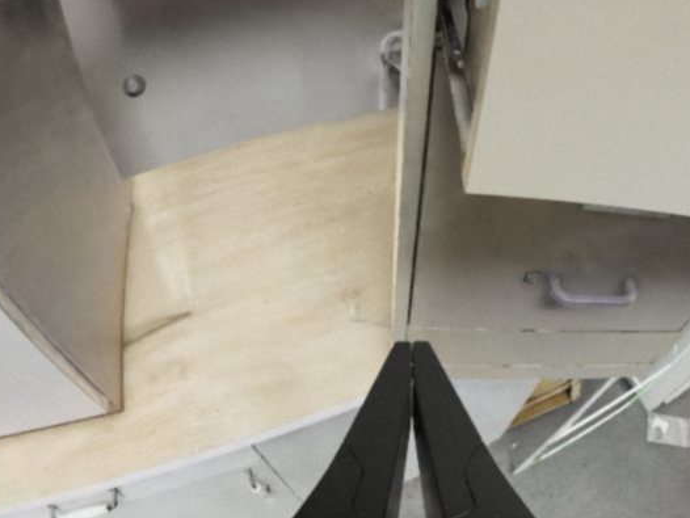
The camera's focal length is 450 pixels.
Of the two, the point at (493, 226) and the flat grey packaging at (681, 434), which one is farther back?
flat grey packaging at (681, 434)
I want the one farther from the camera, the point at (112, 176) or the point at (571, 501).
point at (571, 501)
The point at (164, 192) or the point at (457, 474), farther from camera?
point at (164, 192)
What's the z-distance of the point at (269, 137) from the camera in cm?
96.2
